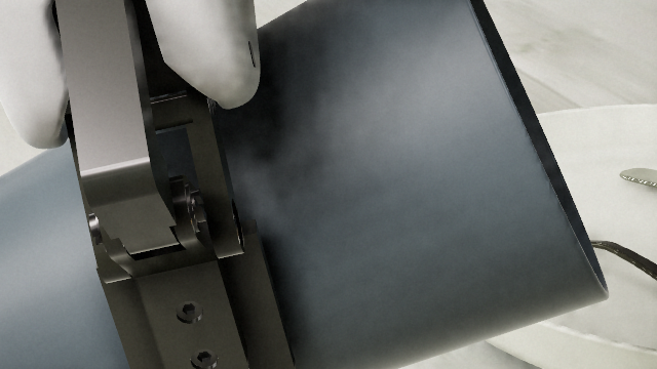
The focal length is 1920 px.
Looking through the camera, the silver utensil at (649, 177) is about 31 inches away.
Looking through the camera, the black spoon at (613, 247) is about 27 inches away.
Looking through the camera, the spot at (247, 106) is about 15 inches away.
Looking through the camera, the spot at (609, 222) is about 30 inches away.
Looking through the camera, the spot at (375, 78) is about 15 inches away.
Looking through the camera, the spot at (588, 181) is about 31 inches away.
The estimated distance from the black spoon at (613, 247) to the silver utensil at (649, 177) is 4 inches.
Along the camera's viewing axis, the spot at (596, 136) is 32 inches out.
